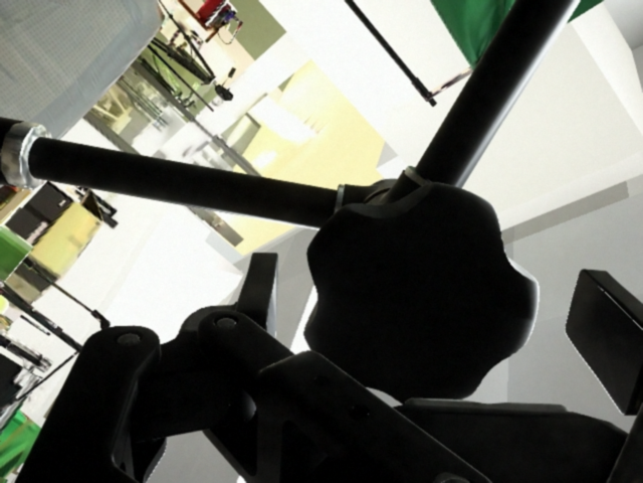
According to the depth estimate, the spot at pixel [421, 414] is 9.4 cm from the camera.
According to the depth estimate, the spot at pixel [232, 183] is 24.7 cm from the camera.
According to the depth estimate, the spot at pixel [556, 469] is 8.3 cm from the camera.
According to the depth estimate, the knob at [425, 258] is 15.6 cm from the camera.
